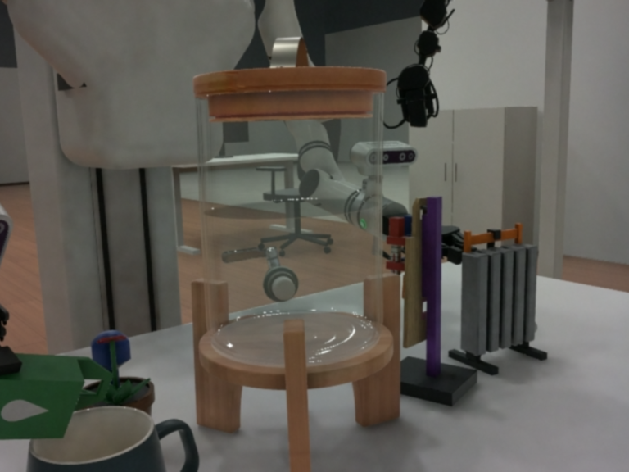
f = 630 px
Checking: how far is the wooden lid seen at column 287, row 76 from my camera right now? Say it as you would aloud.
Four hundred twenty-seven millimetres

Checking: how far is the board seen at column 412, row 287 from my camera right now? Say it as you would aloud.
Six hundred forty-two millimetres

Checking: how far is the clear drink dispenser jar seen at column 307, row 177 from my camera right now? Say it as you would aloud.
Four hundred forty-four millimetres

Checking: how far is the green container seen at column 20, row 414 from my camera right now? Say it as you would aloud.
Three hundred sixty-nine millimetres

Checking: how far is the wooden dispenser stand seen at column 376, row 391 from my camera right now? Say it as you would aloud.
Five hundred eighty-eight millimetres

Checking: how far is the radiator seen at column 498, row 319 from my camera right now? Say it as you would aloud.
Seven hundred twenty-three millimetres

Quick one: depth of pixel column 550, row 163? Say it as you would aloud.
One thousand seven hundred thirty-four millimetres

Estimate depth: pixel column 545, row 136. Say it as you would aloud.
One thousand seven hundred thirty-four millimetres

